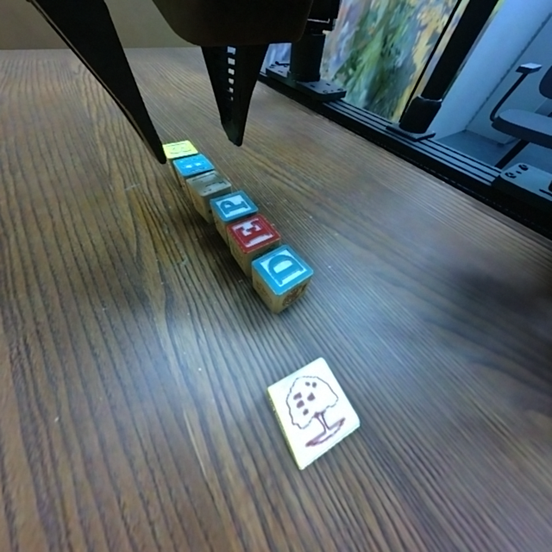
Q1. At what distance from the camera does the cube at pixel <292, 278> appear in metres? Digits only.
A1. 0.116

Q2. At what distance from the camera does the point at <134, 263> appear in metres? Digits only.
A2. 0.150

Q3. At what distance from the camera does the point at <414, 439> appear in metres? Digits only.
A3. 0.100

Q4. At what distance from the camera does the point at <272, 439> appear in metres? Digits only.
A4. 0.097

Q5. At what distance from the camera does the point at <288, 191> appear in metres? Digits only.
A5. 0.217

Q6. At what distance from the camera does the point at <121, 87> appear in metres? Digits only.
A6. 0.083

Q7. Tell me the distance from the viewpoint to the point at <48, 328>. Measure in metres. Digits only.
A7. 0.119

